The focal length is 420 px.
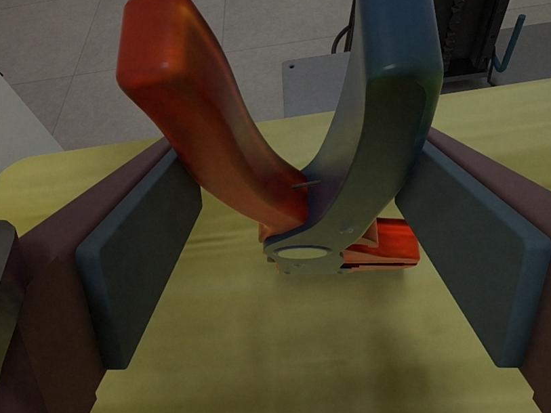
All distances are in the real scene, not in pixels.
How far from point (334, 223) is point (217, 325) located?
0.137m

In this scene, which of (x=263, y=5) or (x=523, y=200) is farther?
(x=263, y=5)

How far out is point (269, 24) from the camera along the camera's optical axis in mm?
1633

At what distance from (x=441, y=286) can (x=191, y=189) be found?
0.177 m

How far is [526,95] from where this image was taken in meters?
0.294

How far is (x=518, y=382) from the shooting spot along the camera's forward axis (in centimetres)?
20.0

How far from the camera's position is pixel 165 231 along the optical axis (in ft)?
0.256

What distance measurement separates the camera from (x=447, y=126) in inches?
11.38

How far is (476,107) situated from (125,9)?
0.284 metres

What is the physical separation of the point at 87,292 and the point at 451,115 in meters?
0.291

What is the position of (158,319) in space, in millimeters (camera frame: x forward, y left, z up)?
(243, 68, -66)

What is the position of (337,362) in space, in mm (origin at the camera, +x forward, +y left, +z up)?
(216, -32, -80)

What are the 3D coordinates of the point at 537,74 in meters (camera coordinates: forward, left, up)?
(0.758, -0.464, 0.235)

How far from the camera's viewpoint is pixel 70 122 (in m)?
1.493

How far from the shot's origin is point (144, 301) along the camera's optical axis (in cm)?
6.6

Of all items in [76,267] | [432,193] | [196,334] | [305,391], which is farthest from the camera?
[196,334]

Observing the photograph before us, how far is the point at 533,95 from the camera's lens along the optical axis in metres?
0.293

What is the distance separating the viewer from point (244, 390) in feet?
0.704

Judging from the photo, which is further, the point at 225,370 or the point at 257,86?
the point at 257,86

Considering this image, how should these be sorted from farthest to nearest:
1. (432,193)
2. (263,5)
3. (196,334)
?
(263,5), (196,334), (432,193)

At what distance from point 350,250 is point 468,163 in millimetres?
98

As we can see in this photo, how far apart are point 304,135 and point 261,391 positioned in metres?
0.174

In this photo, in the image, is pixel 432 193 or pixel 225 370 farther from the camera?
pixel 225 370
